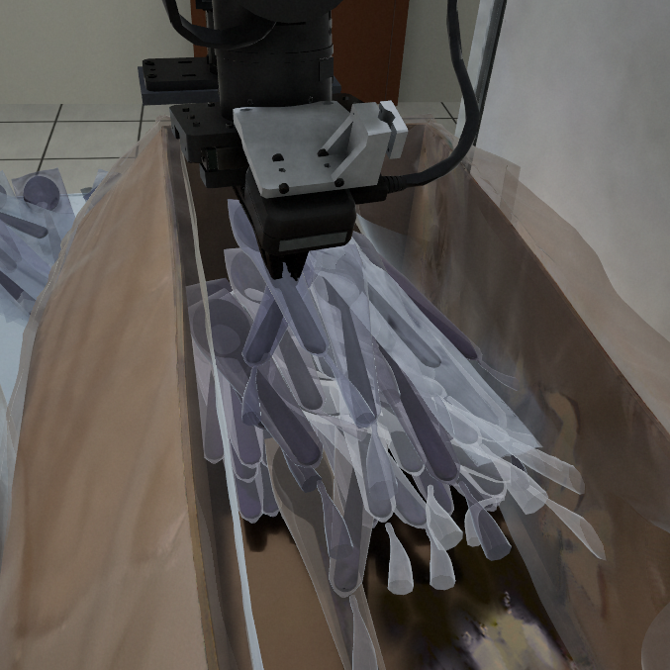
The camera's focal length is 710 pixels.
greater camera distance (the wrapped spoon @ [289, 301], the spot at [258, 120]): wrapped spoon @ [289, 301]
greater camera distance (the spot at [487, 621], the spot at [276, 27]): spot at [487, 621]
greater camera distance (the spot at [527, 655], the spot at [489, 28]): spot at [489, 28]
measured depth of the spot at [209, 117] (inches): 13.9
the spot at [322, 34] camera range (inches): 13.0
